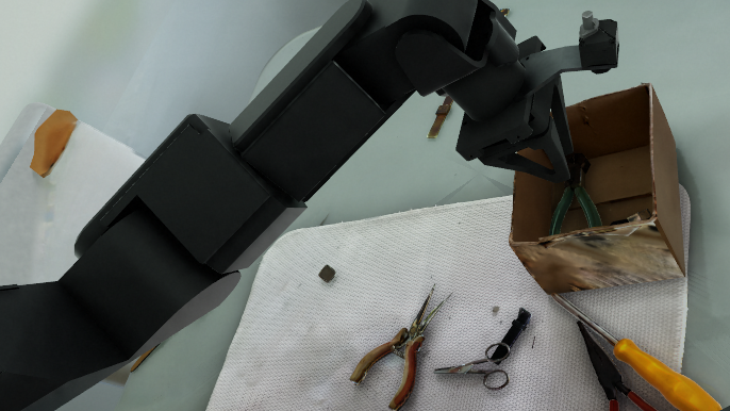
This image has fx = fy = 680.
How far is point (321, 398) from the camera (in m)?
0.78
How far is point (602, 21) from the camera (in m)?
0.48
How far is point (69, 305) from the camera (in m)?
0.52
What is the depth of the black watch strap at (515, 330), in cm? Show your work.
Actual span ≈ 3.8 cm
Edge pixels: (508, 344), (527, 310)
Span in pixels = sqrt((527 - 508)^2 + (344 - 310)^2) = 39 px
Distance from the camera = focal length * actual span / span in pixels = 680 * 3.8 / 39 = 66.3 cm
